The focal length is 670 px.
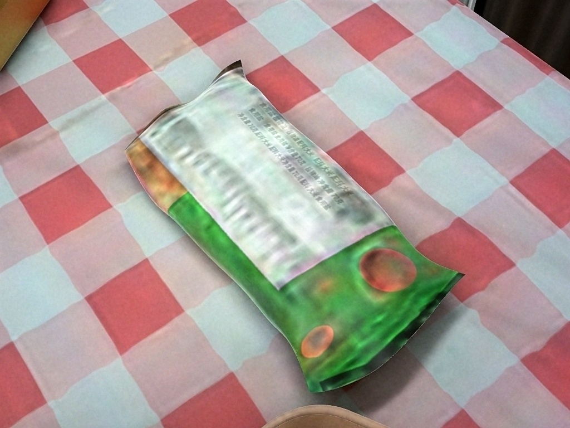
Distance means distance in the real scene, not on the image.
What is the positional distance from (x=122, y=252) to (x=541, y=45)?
0.450 m

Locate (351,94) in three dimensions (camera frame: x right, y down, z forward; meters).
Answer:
(0.042, -0.076, 0.427)

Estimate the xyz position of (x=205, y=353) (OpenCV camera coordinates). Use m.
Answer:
(-0.041, 0.071, 0.341)

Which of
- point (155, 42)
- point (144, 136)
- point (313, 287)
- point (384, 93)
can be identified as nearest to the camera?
point (313, 287)

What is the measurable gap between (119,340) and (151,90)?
170 mm

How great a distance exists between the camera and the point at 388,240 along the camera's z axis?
342 mm

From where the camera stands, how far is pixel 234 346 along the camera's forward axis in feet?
1.124

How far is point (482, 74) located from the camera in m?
0.433

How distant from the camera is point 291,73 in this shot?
438mm

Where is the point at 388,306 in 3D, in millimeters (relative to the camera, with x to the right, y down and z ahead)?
(49, 44, 320)

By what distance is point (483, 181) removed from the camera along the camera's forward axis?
39.0cm

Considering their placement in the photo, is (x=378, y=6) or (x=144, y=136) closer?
(x=144, y=136)

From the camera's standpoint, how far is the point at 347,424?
0.898 feet

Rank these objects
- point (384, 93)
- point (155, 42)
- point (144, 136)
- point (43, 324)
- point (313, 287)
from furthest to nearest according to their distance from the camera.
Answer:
1. point (155, 42)
2. point (384, 93)
3. point (144, 136)
4. point (43, 324)
5. point (313, 287)

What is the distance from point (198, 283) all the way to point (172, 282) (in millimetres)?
14

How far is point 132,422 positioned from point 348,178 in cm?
16.6

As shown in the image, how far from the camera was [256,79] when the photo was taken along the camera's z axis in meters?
0.436

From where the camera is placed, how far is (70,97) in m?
0.433

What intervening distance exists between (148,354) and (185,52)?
8.27 inches

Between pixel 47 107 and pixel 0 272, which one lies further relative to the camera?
pixel 47 107

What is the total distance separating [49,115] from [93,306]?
5.51 inches

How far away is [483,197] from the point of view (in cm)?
38.5

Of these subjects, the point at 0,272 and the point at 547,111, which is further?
the point at 547,111
